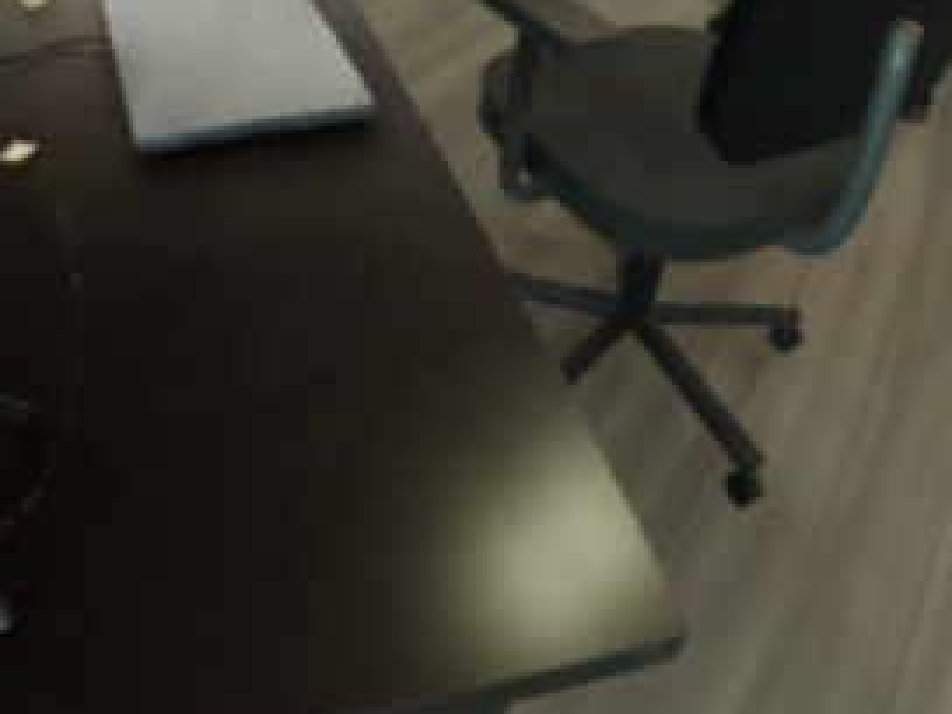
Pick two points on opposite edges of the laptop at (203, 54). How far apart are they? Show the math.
Actual size ~ 17.3 cm
Opposite edges: (119, 68), (331, 35)
Size in the image = sqrt((331 - 119)**2 + (68 - 35)**2) = 215 px
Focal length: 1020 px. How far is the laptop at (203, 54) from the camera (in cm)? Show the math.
Depth = focal length * actual size / size in the image = 1020 * 17.3 / 215 = 82.1 cm
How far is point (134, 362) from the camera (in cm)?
54.7
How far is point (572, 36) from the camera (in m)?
0.94
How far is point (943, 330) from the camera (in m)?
1.70
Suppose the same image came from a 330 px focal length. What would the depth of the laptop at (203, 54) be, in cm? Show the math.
Depth = focal length * actual size / size in the image = 330 * 17.3 / 215 = 26.6 cm
